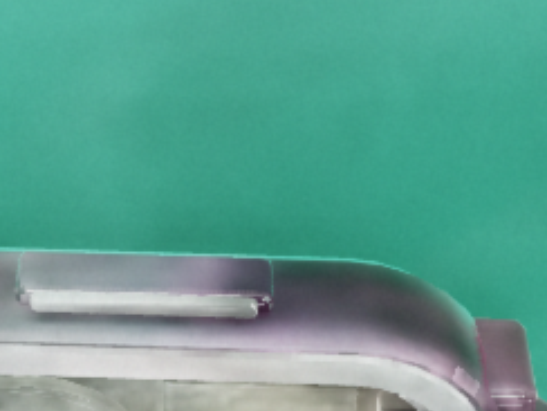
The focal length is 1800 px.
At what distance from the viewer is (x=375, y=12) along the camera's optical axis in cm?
13.4

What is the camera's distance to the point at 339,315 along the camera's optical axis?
0.364 ft

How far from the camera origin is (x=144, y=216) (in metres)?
0.15

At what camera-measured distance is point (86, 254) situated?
0.11 metres

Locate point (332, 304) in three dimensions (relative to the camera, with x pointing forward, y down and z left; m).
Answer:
(0.112, 0.006, -0.004)

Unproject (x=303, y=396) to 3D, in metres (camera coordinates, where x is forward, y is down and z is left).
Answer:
(0.120, 0.013, -0.002)

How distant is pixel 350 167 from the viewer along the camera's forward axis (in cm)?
14.4

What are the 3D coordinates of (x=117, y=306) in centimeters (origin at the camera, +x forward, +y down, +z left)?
(10.9, 0.6, 0.9)

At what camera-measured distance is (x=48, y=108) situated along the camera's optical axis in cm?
13.8

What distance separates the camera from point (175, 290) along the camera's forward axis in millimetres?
110

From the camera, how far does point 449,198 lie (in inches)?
5.76

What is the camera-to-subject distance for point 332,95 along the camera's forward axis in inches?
5.47
